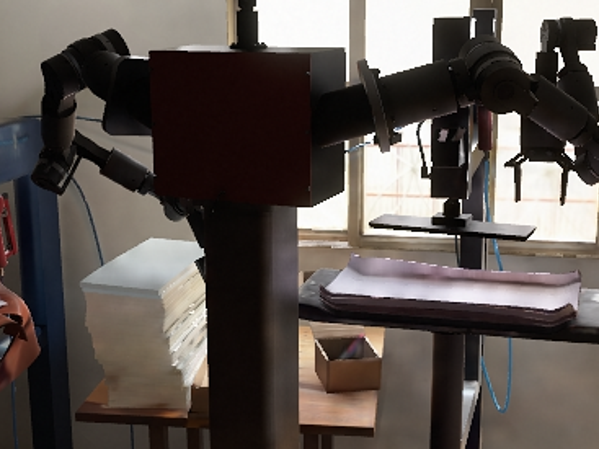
Distance of the flat black bar at pixel [457, 221] relative to the spot at pixel [227, 151], in meters? No need to be exact. Leave out the unit.

0.6

What's the distance from my viewpoint to the open brown box at pixel [332, 346], in meters? No need to be exact. Leave out the unit.

2.7

I'd like the distance from the camera to the flat black bar at pixel [457, 221]. [meters] No need to be exact. Leave out the unit.

2.2

Depth difference? the spot at pixel [131, 23] vs. the spot at pixel [487, 283]. [meters] No need to be exact. Leave out the unit.

0.7

Estimate the distance between the camera and the spot at pixel [227, 151]. [meters] No need to be exact. Leave out the unit.

1.8

Pick the nearer of the spot at pixel [36, 307] and the spot at pixel [255, 46].

spot at pixel [255, 46]

